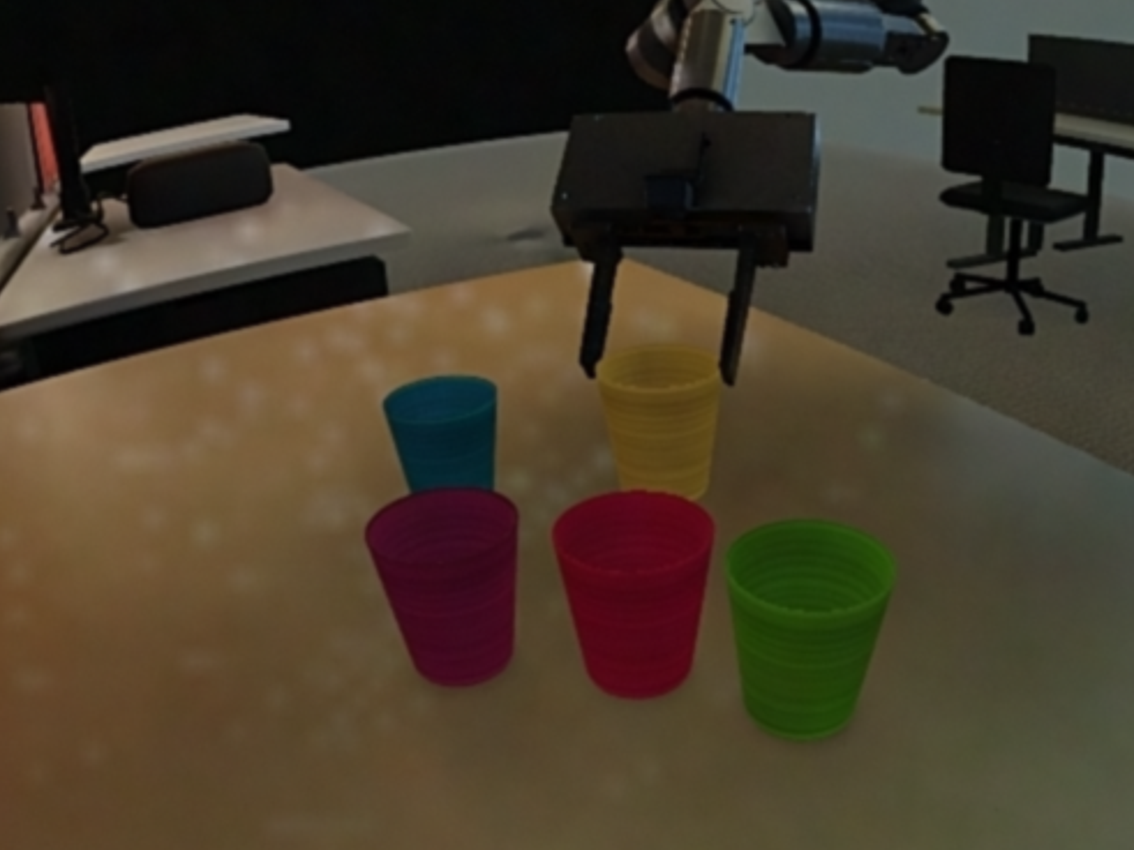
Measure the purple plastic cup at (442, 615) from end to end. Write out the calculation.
True size ≈ 10.2 cm
Edges: (442, 487), (442, 685)
Apparent size = 685 - 487 = 198 px
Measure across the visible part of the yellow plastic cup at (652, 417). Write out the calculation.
True size ≈ 6.5 cm
Edges: (605, 411), (715, 426)
Apparent size = √((715 - 605)² + (426 - 411)²) = 111 px
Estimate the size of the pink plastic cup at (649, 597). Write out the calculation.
True size ≈ 10.1 cm
Edges: (623, 492), (672, 690)
Apparent size = √((672 - 623)² + (690 - 492)²) = 204 px
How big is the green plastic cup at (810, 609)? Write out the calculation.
True size ≈ 10.2 cm
Edges: (810, 519), (810, 739)
Apparent size = 739 - 519 = 220 px
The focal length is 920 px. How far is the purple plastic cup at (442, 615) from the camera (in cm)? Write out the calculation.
Depth = focal length · true size / apparent size = 920 · 10.2 / 198 = 47.4 cm
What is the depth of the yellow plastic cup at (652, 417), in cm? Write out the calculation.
Depth = focal length · true size / apparent size = 920 · 6.5 / 111 = 53.9 cm
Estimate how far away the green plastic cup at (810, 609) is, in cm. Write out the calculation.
Depth = focal length · true size / apparent size = 920 · 10.2 / 220 = 42.7 cm
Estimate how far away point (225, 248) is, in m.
1.456
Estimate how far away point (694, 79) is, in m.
0.578
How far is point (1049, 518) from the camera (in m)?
0.566
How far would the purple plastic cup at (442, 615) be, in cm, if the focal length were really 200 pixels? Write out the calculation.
Depth = focal length · true size / apparent size = 200 · 10.2 / 198 = 10.3 cm
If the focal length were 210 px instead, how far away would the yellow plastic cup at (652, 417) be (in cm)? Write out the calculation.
Depth = focal length · true size / apparent size = 210 · 6.5 / 111 = 12.3 cm
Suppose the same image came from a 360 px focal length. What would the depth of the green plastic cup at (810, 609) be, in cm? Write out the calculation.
Depth = focal length · true size / apparent size = 360 · 10.2 / 220 = 16.7 cm
